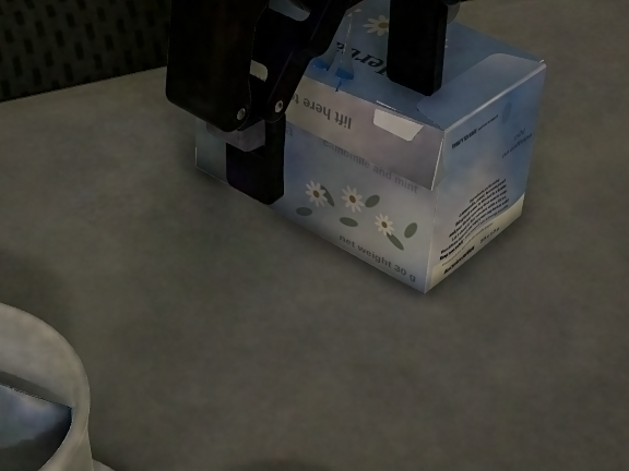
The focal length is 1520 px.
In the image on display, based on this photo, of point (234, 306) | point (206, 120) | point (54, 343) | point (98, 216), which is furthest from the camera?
point (98, 216)

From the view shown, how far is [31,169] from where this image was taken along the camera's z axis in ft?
2.202

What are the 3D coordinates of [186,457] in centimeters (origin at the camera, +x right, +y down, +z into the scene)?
(-4.6, 8.0, 54.4)

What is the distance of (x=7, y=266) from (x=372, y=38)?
17.6 cm

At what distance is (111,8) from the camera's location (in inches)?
32.46

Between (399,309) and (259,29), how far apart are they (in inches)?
6.19

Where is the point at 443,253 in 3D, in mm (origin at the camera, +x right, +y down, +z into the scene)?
(52, 7, 607)

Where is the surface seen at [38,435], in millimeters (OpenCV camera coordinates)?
(-81, 59, 446)

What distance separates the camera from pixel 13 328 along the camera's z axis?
1.477 ft

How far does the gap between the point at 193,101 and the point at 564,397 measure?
0.630ft

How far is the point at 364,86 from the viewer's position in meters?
0.586

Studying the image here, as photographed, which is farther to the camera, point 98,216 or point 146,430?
point 98,216

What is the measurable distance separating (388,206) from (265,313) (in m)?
0.065

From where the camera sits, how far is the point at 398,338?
59.5 cm

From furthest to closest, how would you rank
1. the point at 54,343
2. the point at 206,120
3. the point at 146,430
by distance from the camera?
the point at 146,430, the point at 206,120, the point at 54,343

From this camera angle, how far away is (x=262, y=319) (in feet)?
1.970

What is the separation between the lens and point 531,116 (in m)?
0.616

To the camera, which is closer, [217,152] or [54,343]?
[54,343]

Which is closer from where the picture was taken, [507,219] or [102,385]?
[102,385]

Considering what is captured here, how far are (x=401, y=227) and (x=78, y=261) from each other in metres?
0.134

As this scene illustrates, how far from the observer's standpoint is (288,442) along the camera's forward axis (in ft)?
1.807

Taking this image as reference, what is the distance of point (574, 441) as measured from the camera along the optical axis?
21.88 inches

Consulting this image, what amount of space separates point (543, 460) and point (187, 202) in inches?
7.86
